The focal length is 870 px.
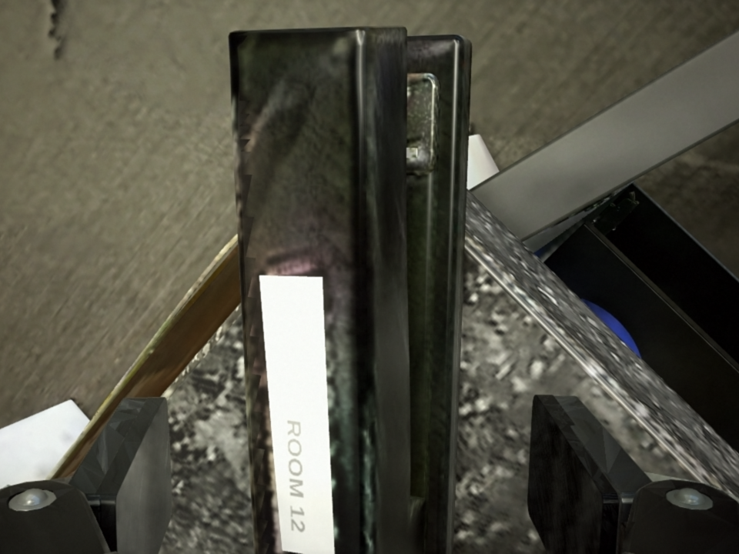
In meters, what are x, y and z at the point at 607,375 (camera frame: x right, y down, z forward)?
(0.052, 0.022, 0.194)

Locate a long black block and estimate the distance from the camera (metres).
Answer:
(357, 475), 0.163 metres

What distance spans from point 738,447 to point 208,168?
2.752 ft

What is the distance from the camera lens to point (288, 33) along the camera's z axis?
0.477 feet

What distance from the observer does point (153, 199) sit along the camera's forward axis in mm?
1245

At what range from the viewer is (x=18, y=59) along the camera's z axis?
1294mm

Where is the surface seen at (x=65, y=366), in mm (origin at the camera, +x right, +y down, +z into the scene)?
(-483, 142, 1352)

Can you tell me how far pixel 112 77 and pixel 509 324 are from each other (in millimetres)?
1156

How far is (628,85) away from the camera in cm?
99.6

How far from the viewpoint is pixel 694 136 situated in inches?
8.48

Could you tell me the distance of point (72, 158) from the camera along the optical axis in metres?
1.285

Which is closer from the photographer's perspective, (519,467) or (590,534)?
(590,534)

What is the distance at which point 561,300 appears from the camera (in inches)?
8.40

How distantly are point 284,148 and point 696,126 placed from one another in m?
0.115

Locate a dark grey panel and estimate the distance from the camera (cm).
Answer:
(540,198), 23.1 cm

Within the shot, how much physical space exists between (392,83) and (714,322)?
0.805 m

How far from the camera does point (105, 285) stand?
1.300m

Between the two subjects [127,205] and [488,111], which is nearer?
[488,111]

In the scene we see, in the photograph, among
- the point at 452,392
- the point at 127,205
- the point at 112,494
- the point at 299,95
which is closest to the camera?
the point at 112,494
